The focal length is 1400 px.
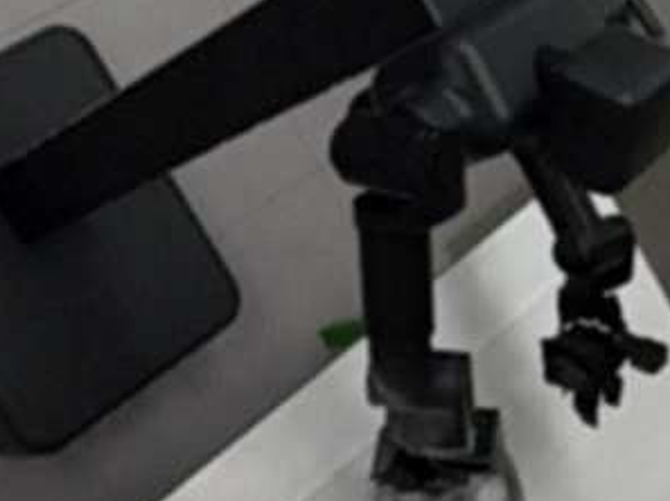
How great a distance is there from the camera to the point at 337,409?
2216mm

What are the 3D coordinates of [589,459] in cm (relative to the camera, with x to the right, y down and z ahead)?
(46.0, 37.6, 251.4)

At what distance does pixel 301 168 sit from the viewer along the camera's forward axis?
10.953 ft

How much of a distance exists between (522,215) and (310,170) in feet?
3.00

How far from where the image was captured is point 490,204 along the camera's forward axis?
12.043ft

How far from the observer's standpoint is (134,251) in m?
2.73

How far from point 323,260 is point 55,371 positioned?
0.90 metres

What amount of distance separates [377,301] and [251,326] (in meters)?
1.59

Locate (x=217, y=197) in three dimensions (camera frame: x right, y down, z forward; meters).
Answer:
(-0.265, -0.119, 3.186)

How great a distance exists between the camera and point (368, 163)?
154.0 cm

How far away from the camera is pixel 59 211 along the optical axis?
8.019 ft

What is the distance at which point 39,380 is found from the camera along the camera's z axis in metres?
2.57

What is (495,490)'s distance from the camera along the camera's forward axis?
2371 millimetres

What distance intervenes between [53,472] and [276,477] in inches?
33.58

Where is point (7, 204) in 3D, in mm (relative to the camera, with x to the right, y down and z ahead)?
(-593, -83, 2560)

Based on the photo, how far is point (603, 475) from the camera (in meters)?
2.53

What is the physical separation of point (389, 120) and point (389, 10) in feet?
0.62

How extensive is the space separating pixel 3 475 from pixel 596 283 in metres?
1.29
